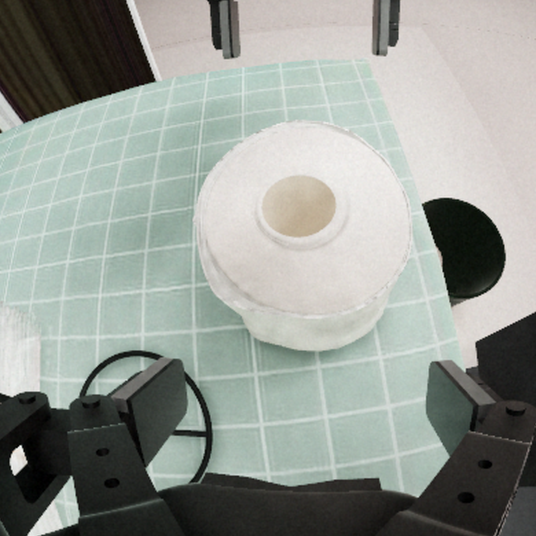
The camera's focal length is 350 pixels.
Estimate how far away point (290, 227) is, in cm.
24.8
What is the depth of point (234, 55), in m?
0.183
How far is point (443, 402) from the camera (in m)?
0.094
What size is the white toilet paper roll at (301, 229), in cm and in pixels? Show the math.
Physical size ~ 15.2 cm
Edges: (251, 333), (350, 130)
Size in pixels = sqrt((350 - 251)**2 + (333 - 130)**2) = 226 px
